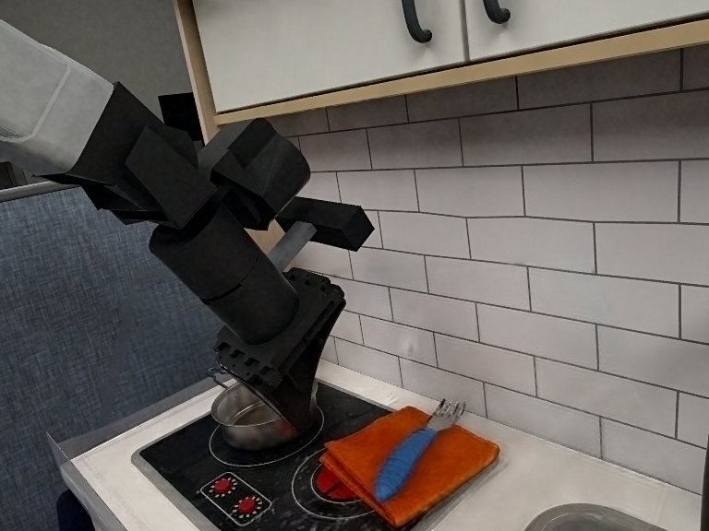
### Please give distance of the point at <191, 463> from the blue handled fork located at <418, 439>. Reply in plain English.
roughly 20.4 cm

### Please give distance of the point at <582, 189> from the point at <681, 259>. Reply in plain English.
roughly 7.3 cm

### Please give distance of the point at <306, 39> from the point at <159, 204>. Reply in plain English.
roughly 18.3 cm

